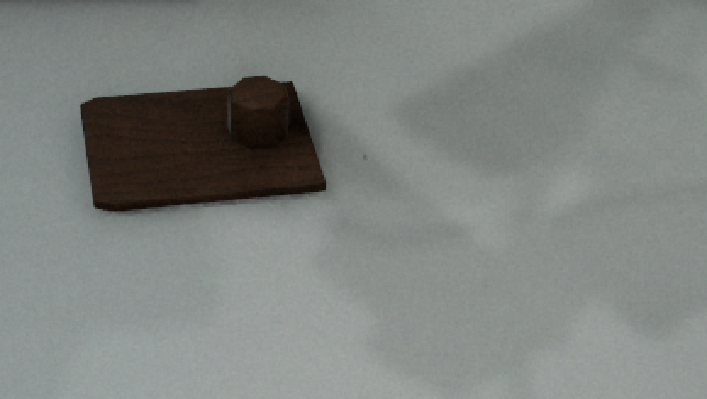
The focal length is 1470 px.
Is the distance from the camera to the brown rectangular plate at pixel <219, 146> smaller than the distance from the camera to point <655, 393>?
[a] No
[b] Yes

a

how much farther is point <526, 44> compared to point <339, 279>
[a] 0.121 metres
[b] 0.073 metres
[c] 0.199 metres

b

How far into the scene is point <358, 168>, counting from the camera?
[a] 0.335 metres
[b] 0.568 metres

a

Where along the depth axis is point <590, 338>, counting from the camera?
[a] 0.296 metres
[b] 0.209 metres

a

